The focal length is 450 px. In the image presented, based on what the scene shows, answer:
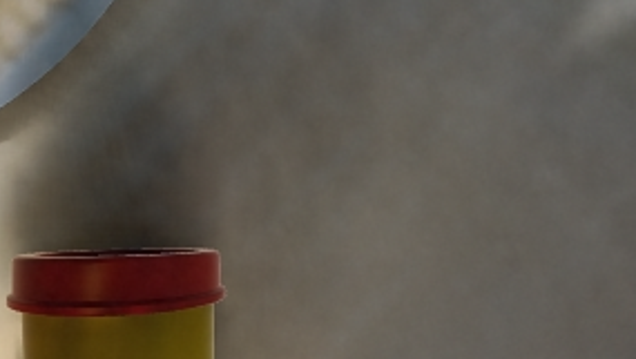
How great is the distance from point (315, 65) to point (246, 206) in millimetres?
44

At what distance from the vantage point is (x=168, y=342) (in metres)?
0.071

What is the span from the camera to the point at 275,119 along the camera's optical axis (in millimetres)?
124

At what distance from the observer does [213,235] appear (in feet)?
0.370

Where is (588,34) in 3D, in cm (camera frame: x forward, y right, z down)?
(15.2, 6.7, -3.9)

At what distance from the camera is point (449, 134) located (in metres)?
0.136

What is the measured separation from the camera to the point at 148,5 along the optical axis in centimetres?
12.1

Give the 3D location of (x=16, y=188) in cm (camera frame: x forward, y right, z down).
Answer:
(10.1, -8.2, 0.2)

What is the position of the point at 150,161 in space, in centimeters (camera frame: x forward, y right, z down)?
(11.2, -4.7, -0.5)

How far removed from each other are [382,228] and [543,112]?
5.5 cm

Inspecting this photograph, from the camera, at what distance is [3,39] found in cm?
9.5

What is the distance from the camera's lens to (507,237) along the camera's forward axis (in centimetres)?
13.4

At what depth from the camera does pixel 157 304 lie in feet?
0.221

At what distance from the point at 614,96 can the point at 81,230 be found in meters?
0.148

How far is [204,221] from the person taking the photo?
0.371 feet
